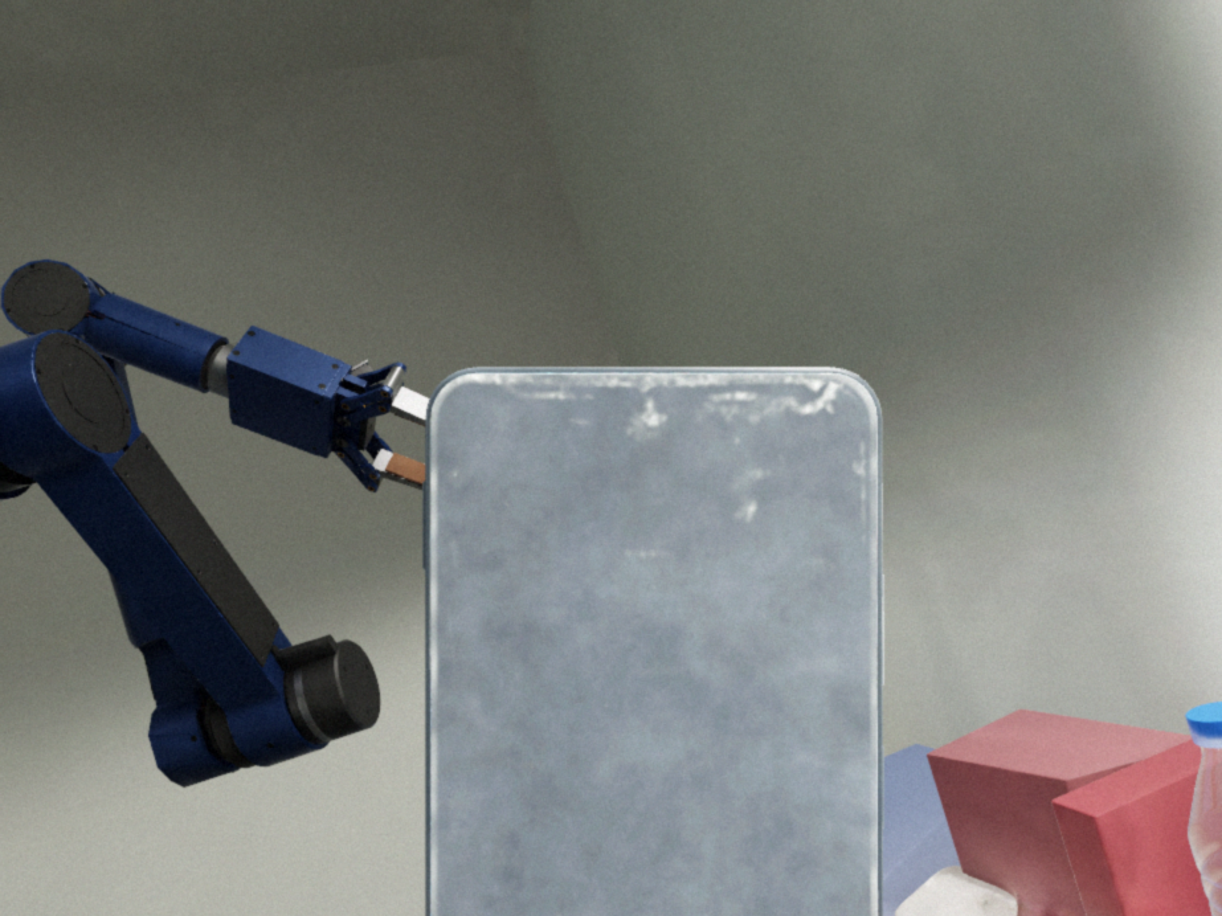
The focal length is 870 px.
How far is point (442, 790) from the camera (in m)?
0.143
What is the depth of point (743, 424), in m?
0.144
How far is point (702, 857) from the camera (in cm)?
14.4
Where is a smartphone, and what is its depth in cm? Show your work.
Location: (613, 543)
Edge pixels: (425, 692), (883, 692)
Apparent size = 883 - 425 = 458 px
Physical size: about 7.5 cm
Depth = focal length * physical size / apparent size = 870 * 7.5 / 458 = 14.2 cm
